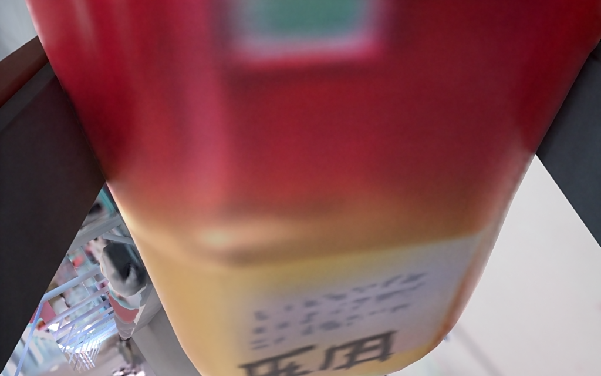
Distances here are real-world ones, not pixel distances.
the point at [227, 108]–the point at [182, 87] distance ... 6 mm
less depth (the point at [227, 108] vs the point at [569, 326]) ... The point at [227, 108]
the point at [182, 87] camera distance ... 62 mm
the point at [210, 346] z-depth ... 114 mm
the point at [49, 50] distance from lens ... 64 mm
the point at [569, 326]–the point at [210, 346] distance ... 455 mm
distance the point at [49, 50] to the point at [496, 55] ... 49 mm
measured depth of the point at [19, 59] ... 75 mm
